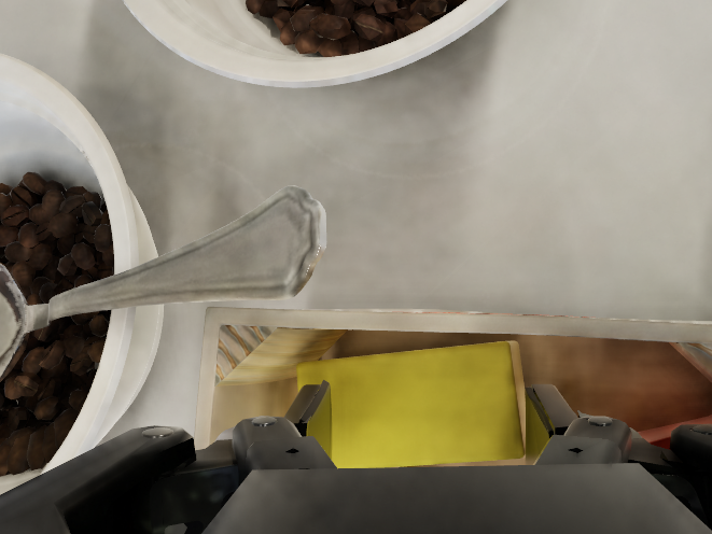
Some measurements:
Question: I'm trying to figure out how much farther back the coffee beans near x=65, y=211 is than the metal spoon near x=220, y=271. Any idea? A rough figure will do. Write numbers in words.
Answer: ten centimetres

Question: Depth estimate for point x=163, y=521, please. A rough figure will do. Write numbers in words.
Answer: fourteen centimetres

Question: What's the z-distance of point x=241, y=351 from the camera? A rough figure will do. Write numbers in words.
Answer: eighteen centimetres

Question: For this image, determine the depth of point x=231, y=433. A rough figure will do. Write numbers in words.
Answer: sixteen centimetres

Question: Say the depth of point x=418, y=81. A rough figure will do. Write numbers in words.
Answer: twenty-four centimetres

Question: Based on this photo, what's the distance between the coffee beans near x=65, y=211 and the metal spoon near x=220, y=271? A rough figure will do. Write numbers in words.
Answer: twelve centimetres

